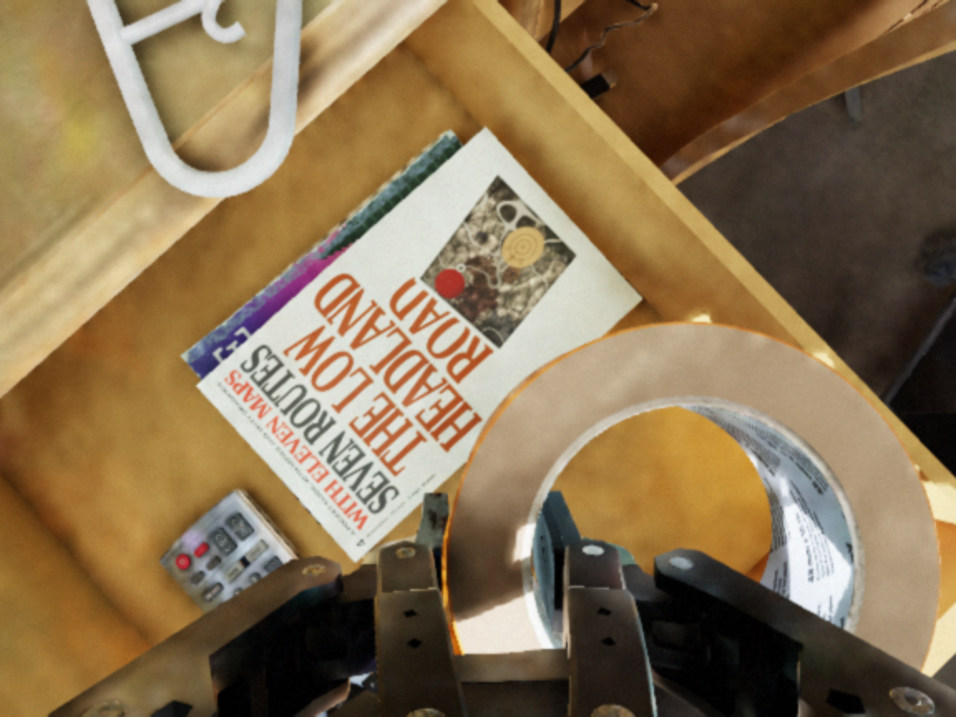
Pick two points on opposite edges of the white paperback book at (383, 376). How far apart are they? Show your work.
Physical span ~ 17.4 cm
Opposite edges: (277, 473), (564, 214)
Span in pixels = sqrt((564 - 277)**2 + (473 - 214)**2) = 387 px
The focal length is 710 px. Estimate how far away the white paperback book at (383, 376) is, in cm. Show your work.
Distance from the camera = focal length * physical span / span in pixels = 710 * 17.4 / 387 = 31.9 cm
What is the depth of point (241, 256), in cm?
36.9
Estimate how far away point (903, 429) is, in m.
0.256
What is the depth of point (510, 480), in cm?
16.9
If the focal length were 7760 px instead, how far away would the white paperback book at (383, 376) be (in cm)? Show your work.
Distance from the camera = focal length * physical span / span in pixels = 7760 * 17.4 / 387 = 348.9 cm
